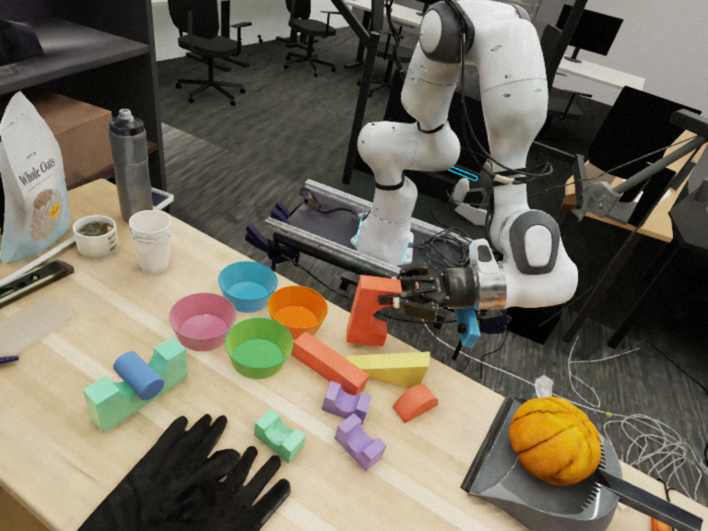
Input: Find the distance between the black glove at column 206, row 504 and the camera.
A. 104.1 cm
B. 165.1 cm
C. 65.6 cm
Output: C
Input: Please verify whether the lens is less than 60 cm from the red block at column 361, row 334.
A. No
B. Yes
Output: A
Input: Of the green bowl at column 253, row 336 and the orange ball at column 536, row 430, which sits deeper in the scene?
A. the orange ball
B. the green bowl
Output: B
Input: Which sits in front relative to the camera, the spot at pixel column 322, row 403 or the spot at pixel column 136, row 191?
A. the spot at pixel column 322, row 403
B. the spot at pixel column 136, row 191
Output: A
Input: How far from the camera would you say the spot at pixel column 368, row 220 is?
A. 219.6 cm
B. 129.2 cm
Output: B
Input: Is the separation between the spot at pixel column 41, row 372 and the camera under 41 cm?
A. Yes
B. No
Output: B
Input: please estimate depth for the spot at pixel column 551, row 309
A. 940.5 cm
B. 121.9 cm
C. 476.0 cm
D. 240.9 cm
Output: D
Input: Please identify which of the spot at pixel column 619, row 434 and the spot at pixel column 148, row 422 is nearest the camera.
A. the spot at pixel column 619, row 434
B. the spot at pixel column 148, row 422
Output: B
